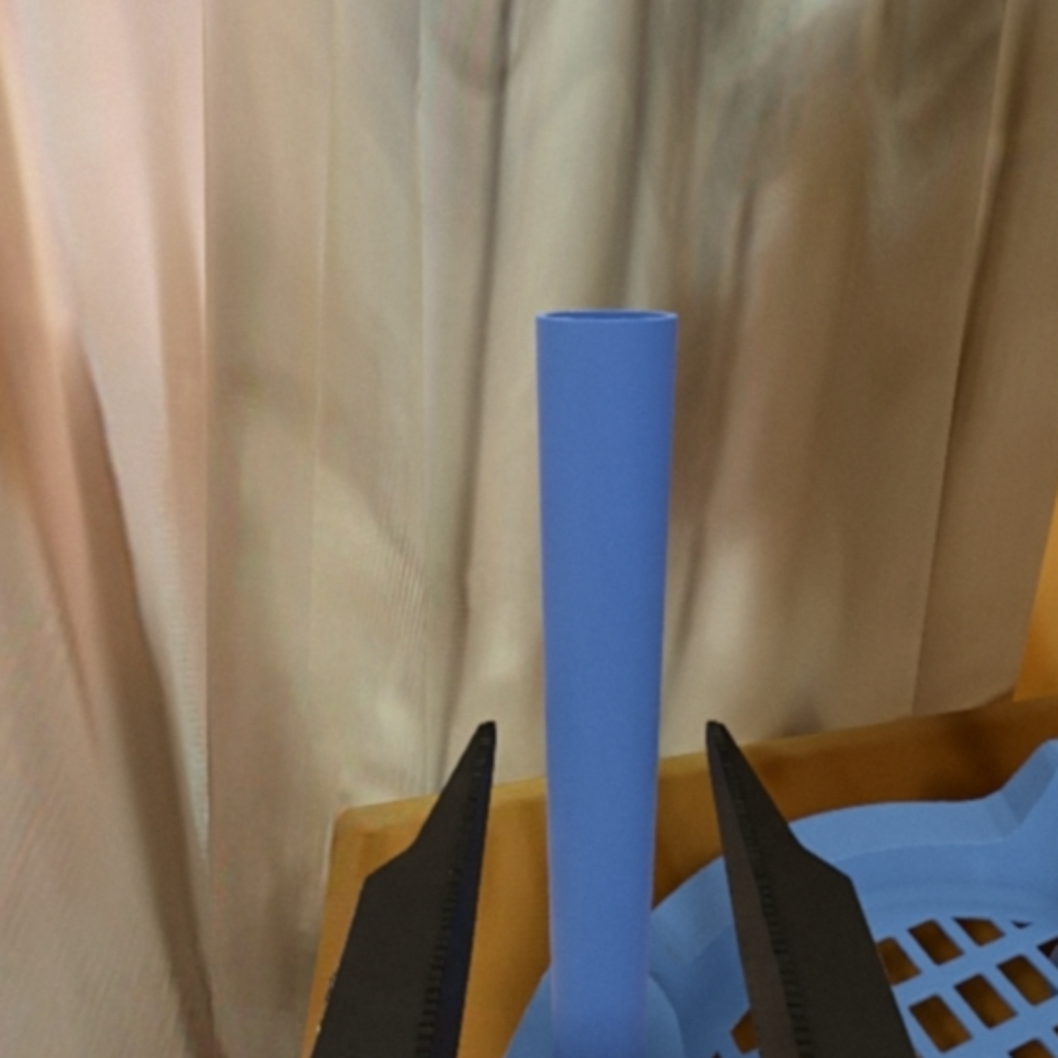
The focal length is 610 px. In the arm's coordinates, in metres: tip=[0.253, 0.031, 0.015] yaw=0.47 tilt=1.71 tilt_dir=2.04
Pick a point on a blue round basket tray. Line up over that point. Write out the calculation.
Blue round basket tray: at (1047, 842)
Where the gripper would land: (598, 953)
Gap right in the image ~ 0.169 m
Gap up in the image ~ 0.074 m
Image right, in the arm's axes = (cos(yaw), sin(yaw)) = (cos(0.47), sin(0.47)) = (0.892, 0.453)
Image up, in the arm's axes = (-sin(yaw), cos(yaw)) = (-0.453, 0.892)
Move = gap right * image right + gap up * image up = 0.169 * (0.892, 0.453) + 0.074 * (-0.453, 0.892) = (0.117, 0.143) m
Goal = tip + move = (0.253, 0.031) + (0.117, 0.143) = (0.370, 0.174) m
Distance to move = sqrt(0.117**2 + 0.143**2) = 0.185 m
Lined up already (within 0.02 m)? 0.185 >= 0.02, so no
